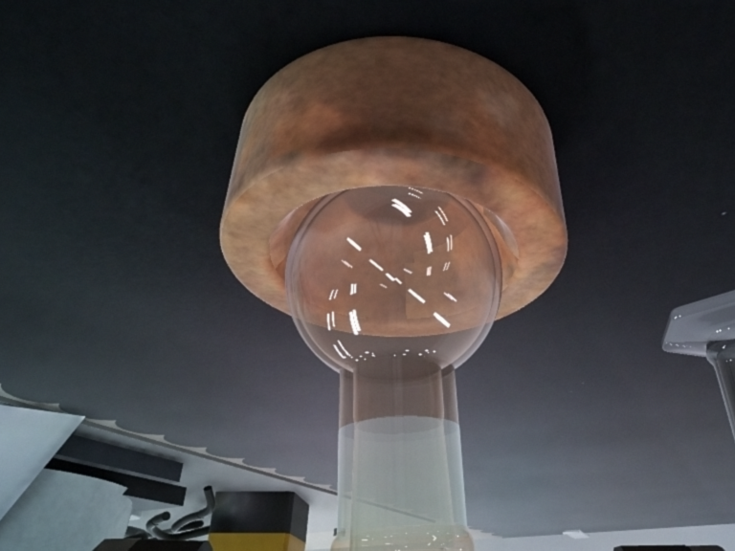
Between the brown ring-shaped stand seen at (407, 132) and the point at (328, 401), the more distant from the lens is the point at (328, 401).
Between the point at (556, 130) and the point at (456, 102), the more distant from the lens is the point at (556, 130).
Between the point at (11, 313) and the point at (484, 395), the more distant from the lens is the point at (484, 395).
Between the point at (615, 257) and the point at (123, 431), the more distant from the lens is the point at (123, 431).
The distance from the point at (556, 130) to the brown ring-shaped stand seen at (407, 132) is 0.053 metres.
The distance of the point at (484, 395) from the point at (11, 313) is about 0.213 metres.
